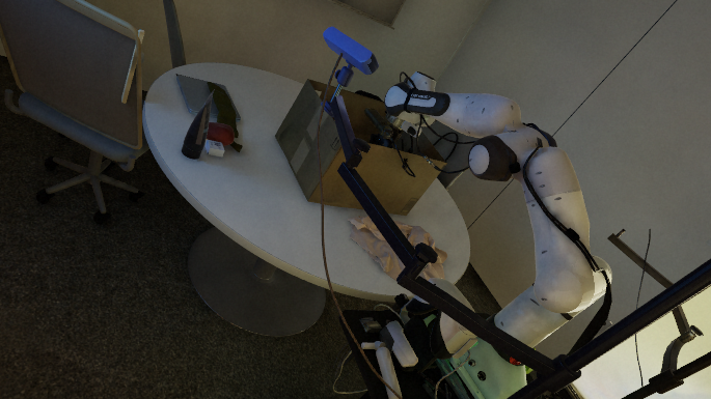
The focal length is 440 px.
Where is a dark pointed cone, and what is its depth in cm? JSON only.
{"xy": [198, 125], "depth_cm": 125.0}
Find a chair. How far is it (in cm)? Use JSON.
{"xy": [88, 101], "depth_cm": 151.1}
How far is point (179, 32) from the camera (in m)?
1.783
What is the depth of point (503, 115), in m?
1.028
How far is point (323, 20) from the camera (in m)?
2.956
